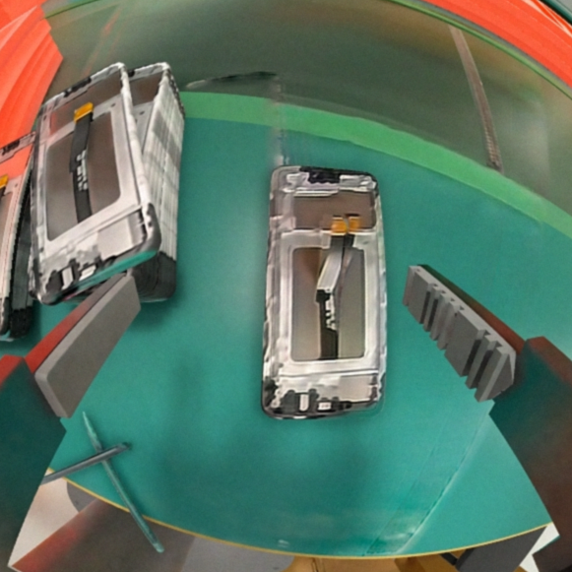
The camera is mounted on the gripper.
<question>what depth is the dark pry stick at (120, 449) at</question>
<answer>14.5 centimetres</answer>
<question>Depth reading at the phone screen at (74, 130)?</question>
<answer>13.0 centimetres</answer>
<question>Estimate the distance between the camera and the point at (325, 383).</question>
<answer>16.6 centimetres</answer>
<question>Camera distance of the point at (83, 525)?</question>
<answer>18.4 centimetres</answer>
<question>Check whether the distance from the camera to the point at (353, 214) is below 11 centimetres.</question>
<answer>No</answer>
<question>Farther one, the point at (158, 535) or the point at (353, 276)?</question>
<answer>The point at (158, 535)</answer>
